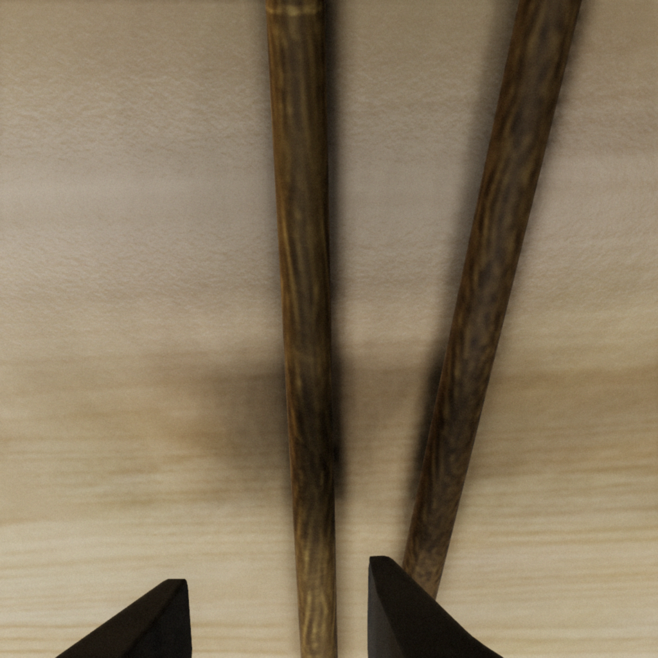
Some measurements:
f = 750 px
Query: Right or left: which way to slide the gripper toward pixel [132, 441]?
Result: Left
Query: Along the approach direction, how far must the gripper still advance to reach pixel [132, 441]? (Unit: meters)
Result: About 0.010 meters
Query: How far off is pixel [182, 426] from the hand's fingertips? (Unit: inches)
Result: About 1.1 inches
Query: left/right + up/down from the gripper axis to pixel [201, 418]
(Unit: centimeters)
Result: 1.1 centimeters left / 2.5 centimeters up
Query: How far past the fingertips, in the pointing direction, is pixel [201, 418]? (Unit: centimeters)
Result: About 0.8 centimeters
